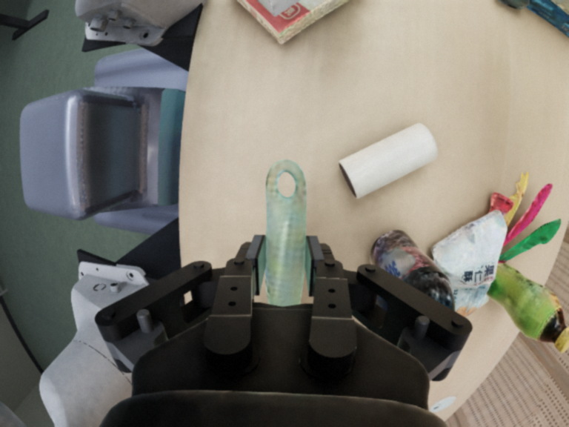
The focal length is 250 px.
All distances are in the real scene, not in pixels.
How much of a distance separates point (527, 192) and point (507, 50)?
0.217 m

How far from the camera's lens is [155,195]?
46.9 cm

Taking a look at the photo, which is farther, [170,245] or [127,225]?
[127,225]

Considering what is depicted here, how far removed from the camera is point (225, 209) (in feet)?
0.951

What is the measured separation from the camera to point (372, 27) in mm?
216

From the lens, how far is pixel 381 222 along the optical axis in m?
0.283

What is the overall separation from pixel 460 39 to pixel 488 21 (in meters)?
0.081

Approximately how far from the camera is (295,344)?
6.4 centimetres

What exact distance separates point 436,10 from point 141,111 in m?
0.512

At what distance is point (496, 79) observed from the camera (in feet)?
0.701

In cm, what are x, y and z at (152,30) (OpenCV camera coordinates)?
(-16.5, -22.7, 21.8)

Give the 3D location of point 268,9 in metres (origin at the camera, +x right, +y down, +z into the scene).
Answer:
(-0.016, -0.199, 0.184)

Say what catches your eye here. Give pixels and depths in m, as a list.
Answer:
- green bottle (518,299): 0.212 m
- colourful feather shuttlecock (538,236): 0.229 m
- white paper roll (390,156): 0.220 m
- green lint roller (287,255): 0.150 m
- food box (304,18): 0.198 m

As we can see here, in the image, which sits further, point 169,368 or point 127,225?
point 127,225

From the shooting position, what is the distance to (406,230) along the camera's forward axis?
0.283 m

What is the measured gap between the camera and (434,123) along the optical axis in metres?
0.243

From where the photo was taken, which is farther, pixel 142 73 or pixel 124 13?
pixel 142 73

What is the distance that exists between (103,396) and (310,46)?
17.76 inches
